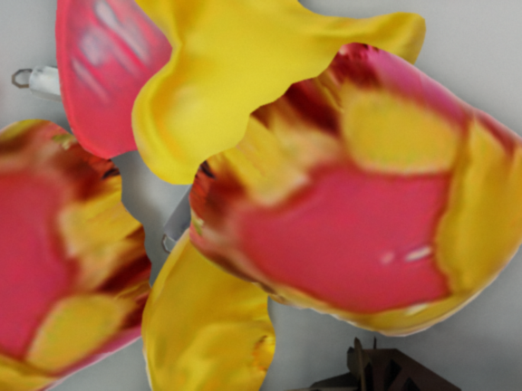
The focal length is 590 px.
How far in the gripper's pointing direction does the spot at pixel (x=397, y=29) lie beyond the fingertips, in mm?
6 millimetres
